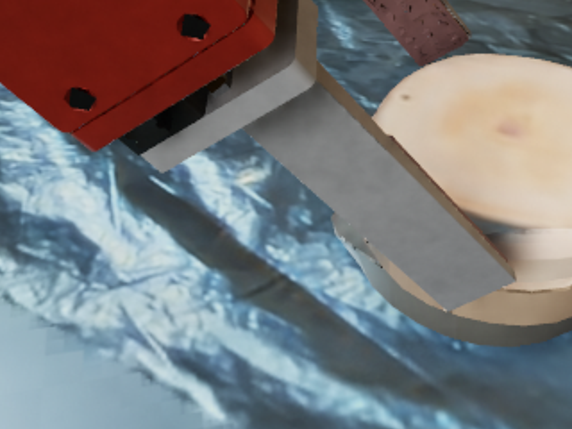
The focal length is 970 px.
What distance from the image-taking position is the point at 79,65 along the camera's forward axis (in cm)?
16.2

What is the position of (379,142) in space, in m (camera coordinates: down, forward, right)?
(-0.015, 0.207, 0.020)

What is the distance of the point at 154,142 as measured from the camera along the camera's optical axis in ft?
0.596

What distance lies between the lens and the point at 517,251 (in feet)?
0.840

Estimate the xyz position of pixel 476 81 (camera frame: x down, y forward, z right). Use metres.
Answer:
(-0.041, 0.297, 0.059)

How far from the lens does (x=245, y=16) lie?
154mm

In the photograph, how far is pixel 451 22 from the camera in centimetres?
30.6

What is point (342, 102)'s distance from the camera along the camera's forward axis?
19.9 cm

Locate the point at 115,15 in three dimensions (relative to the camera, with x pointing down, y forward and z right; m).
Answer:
(-0.032, 0.155, -0.027)

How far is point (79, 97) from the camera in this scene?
0.168 meters

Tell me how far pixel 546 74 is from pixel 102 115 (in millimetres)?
172

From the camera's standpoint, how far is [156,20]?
0.509 feet

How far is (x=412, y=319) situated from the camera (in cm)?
30.1

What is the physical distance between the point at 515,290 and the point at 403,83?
0.076 m

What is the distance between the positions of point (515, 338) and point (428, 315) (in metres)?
0.027
